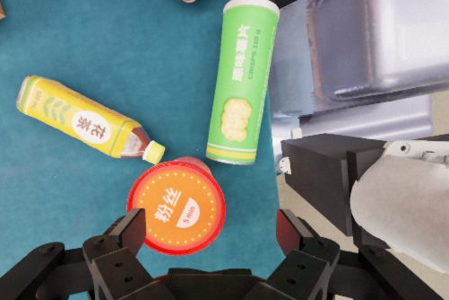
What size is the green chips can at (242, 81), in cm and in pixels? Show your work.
Physical span ≈ 19.4 cm
Endpoints: (232, 163), (252, 5)
Span in pixels = √((252 - 232)² + (163 - 5)²) = 159 px
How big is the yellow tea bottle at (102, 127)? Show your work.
Physical span ≈ 19.1 cm
Endpoints: (20, 87), (147, 150)
Span in pixels = √((147 - 20)² + (150 - 87)²) = 142 px
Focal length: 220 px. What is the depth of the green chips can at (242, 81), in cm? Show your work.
Depth = focal length · physical span / span in pixels = 220 · 19.4 / 159 = 26.8 cm
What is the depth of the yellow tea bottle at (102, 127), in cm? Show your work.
Depth = focal length · physical span / span in pixels = 220 · 19.1 / 142 = 29.6 cm
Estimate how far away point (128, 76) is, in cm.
35.1
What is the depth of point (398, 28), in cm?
30.5
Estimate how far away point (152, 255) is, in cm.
40.0
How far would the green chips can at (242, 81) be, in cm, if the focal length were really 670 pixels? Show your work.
Depth = focal length · physical span / span in pixels = 670 · 19.4 / 159 = 81.7 cm
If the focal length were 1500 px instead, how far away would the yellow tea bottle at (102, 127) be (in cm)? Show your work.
Depth = focal length · physical span / span in pixels = 1500 · 19.1 / 142 = 201.8 cm
